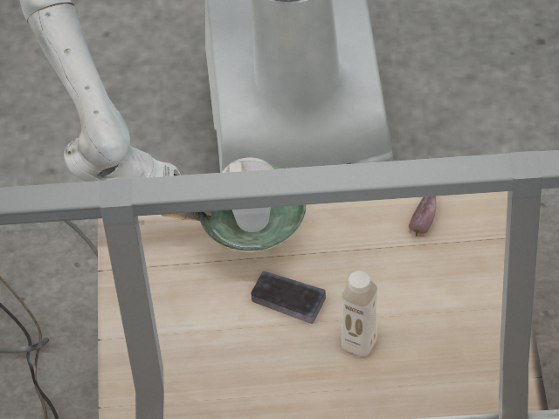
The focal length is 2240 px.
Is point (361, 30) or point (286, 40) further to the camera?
point (361, 30)

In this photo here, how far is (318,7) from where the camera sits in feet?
14.44

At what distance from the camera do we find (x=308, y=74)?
4540 mm

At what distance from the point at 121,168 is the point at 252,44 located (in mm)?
800

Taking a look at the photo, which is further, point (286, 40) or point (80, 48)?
point (286, 40)

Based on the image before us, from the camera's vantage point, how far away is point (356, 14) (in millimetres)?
4818

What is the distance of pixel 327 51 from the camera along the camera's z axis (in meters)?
4.53

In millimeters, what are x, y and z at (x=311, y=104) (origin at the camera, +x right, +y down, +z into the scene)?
(66, -217, 4618)

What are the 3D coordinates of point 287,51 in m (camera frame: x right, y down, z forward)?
(0.017, -0.317, 4.474)

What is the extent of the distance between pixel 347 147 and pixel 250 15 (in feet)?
1.23

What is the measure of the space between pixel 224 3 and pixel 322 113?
0.39 meters

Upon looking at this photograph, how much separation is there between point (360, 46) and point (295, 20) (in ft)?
1.30

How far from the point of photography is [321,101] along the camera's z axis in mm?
4627

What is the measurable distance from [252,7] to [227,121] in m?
0.32

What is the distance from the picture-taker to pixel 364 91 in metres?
4.70

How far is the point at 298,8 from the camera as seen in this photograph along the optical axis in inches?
172.07

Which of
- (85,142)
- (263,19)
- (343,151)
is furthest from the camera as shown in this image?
(343,151)

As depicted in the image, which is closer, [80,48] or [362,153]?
[80,48]

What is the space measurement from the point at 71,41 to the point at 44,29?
0.06 metres

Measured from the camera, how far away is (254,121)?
4.68 metres

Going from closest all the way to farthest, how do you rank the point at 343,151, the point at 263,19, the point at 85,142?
the point at 85,142 < the point at 263,19 < the point at 343,151

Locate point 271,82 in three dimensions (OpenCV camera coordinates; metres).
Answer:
(-0.017, -0.260, 4.578)

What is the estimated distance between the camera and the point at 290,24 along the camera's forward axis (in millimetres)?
4408
